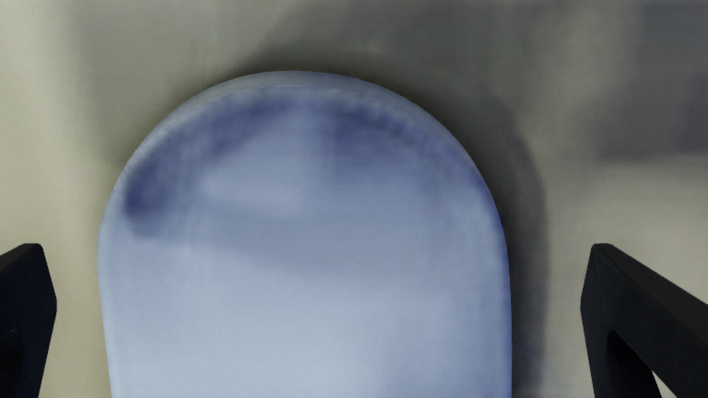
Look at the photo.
**How far into the scene is the spot at 476,52, counting from the camera, in cm?**
Approximately 14.6 centimeters.

**How far into the scene is the spot at 380,255, counting from the camera, in cm?**
Approximately 15.7 centimeters.

**How far into the scene is the spot at 609,16, counting from the camera, in cm?**
Approximately 14.3 centimeters.

**How far into the scene is the spot at 162,156, counting from the camera, in cm?**
Approximately 14.5 centimeters.

**How far into the scene is the spot at 192,148, counting from the camera, in cm?**
Approximately 14.4 centimeters.

**How far into the scene is the spot at 501,349, counting from the camera, in cm?**
Approximately 17.1 centimeters.

